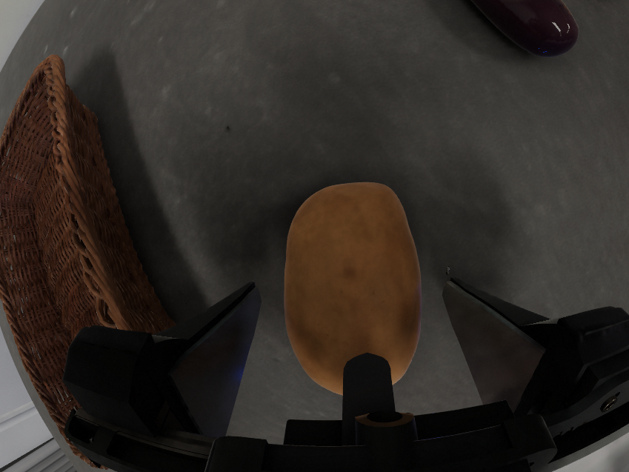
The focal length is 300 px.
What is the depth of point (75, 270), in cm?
16.5
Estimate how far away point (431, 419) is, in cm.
5.9
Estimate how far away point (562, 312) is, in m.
0.140
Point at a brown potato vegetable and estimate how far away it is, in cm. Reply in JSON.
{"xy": [358, 283], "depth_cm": 9.5}
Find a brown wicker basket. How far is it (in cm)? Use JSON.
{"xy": [125, 301], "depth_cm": 13.0}
